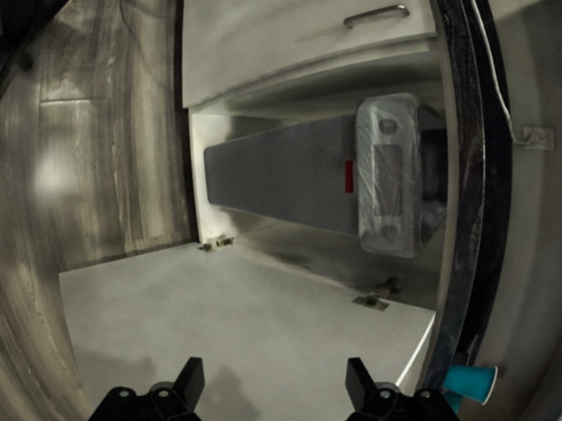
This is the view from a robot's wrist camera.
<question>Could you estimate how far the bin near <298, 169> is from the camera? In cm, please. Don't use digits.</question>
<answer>fifty-six centimetres</answer>
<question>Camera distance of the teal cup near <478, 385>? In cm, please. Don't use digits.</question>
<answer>forty centimetres</answer>
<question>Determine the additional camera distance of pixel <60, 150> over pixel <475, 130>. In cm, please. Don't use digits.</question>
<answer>thirty centimetres</answer>
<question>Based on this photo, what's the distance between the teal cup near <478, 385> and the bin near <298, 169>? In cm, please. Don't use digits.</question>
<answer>sixty-three centimetres</answer>
